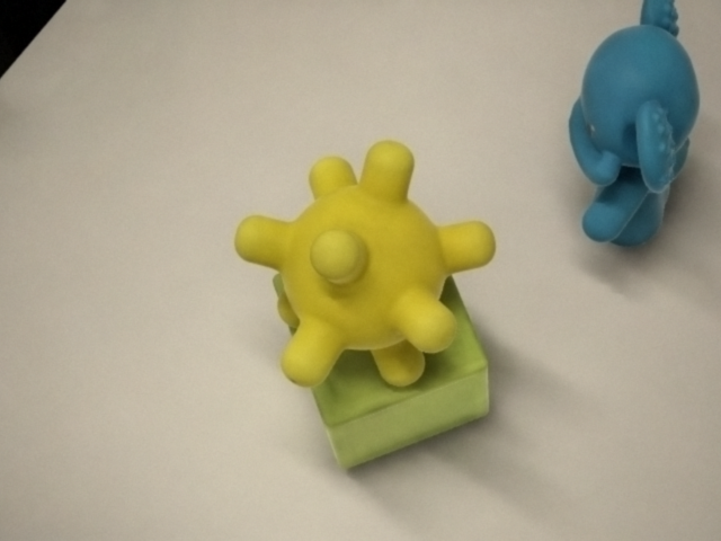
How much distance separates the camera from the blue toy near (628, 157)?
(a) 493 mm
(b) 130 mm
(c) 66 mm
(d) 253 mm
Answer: a
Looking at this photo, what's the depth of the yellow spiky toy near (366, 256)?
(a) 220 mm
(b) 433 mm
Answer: b
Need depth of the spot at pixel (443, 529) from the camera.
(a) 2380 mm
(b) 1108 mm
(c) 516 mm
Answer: c
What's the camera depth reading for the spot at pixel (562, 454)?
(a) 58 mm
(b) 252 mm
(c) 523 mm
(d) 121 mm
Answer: c
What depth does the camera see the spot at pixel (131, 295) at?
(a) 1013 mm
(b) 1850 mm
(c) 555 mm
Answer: c
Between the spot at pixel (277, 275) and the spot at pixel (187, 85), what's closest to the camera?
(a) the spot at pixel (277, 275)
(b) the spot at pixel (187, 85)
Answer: a
